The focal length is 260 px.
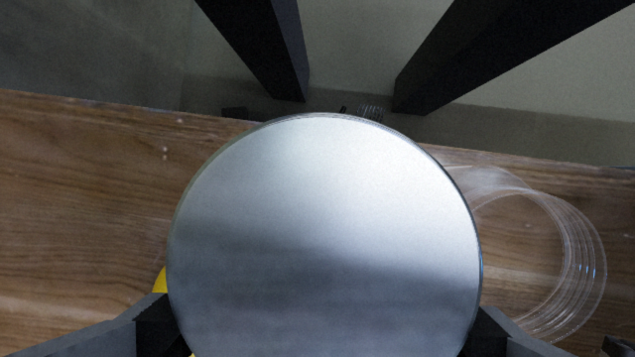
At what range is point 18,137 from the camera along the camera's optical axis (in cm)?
26.8

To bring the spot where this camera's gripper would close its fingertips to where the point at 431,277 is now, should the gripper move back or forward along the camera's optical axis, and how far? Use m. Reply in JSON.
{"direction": "back", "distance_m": 0.020}

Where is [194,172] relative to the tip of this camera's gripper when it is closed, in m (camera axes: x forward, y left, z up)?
(0.176, 0.122, 0.052)

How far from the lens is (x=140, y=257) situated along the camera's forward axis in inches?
10.53

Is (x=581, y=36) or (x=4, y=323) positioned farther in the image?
(x=581, y=36)

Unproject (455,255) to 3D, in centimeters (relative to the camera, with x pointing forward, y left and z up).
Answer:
(6.5, -3.4, -1.9)

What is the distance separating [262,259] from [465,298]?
0.052 meters

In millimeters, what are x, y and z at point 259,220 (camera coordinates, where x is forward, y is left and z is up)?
(67, 15, -11)

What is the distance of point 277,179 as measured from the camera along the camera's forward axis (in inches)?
2.61

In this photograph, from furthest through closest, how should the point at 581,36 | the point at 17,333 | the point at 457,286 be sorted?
the point at 581,36, the point at 17,333, the point at 457,286

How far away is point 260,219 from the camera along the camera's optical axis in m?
0.067

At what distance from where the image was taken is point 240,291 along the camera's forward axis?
0.068m

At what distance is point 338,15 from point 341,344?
1263mm

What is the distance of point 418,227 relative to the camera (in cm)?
6.5

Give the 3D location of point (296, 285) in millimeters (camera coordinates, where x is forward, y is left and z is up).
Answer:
(68, 5, -27)

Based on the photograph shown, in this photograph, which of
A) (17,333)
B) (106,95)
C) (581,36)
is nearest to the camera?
(17,333)

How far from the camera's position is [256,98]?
1.128 metres

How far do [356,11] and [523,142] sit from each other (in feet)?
2.879

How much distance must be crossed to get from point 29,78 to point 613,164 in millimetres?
1927

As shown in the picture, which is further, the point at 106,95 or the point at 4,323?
the point at 106,95

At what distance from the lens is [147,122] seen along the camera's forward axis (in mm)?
262

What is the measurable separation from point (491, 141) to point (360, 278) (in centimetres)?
126.3

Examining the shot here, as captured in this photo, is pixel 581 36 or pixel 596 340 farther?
pixel 581 36

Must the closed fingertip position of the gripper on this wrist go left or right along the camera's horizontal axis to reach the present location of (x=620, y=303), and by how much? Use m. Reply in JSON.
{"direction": "right", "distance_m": 0.287}

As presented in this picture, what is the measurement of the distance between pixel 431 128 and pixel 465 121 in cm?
14.4

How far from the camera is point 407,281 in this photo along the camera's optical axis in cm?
6.6

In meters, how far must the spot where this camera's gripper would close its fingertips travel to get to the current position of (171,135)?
0.245
